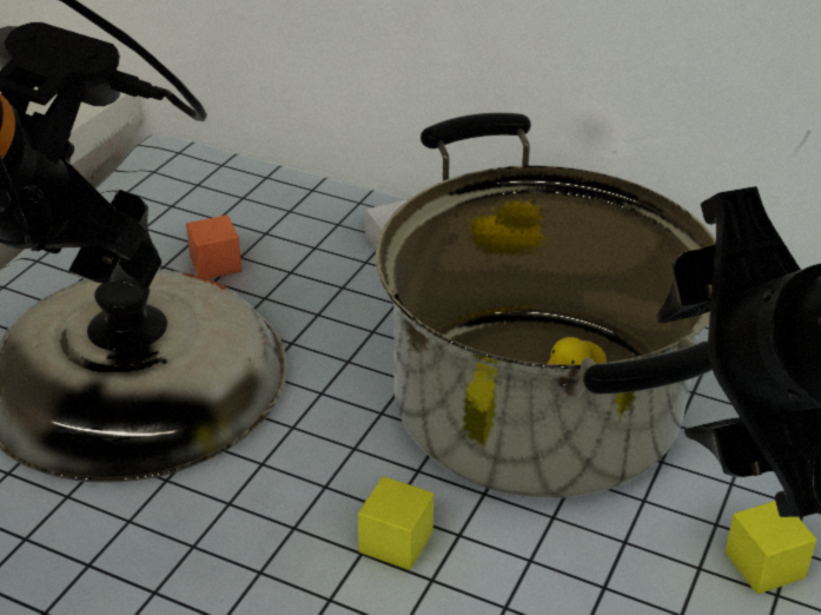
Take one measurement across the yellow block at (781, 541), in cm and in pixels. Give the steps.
Real size: about 5.1 cm
Opposite edges: (730, 558), (810, 532)
Apparent size = sqrt((810 - 730)^2 + (558 - 532)^2) = 84 px
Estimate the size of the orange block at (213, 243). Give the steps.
Real size: about 4.7 cm
Opposite edges: (208, 218), (220, 276)
Apparent size = sqrt((220 - 208)^2 + (276 - 218)^2) = 59 px
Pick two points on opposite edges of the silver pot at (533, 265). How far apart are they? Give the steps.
Real size: about 22.1 cm
Opposite edges: (379, 236), (687, 398)
Apparent size = sqrt((687 - 379)^2 + (398 - 236)^2) = 348 px
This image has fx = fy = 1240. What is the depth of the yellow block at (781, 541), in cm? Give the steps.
Distance from the camera = focal length * real size / apparent size = 1240 * 5.1 / 84 = 75.3 cm
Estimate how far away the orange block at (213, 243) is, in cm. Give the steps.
Distance from the camera = focal length * real size / apparent size = 1240 * 4.7 / 59 = 98.8 cm
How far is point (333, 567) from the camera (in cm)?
72.8
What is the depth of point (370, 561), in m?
0.733
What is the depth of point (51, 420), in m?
0.781
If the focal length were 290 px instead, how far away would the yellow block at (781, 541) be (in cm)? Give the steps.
Distance from the camera = focal length * real size / apparent size = 290 * 5.1 / 84 = 17.6 cm
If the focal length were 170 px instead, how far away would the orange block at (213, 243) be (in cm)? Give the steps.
Distance from the camera = focal length * real size / apparent size = 170 * 4.7 / 59 = 13.5 cm
